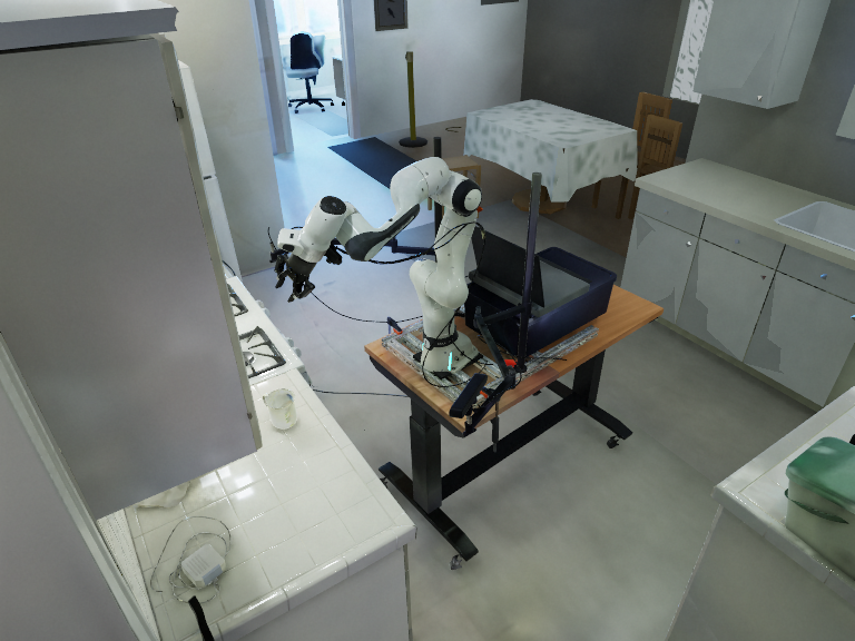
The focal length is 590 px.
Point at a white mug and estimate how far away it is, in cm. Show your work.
Pixel: (276, 411)
Edge pixels: (276, 389), (289, 428)
Size in the image = sqrt((289 - 276)^2 + (428 - 389)^2) = 41 px
Actual size: about 12.6 cm
Distance = focal length * actual size / size in the image = 590 * 12.6 / 41 = 181.3 cm
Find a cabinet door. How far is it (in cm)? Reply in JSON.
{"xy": [223, 287], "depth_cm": 94.7}
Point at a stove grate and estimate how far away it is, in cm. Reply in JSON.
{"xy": [249, 334], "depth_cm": 225.5}
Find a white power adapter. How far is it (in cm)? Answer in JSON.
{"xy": [198, 566], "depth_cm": 141.1}
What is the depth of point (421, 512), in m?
2.566
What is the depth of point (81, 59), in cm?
70.7
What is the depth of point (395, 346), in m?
2.290
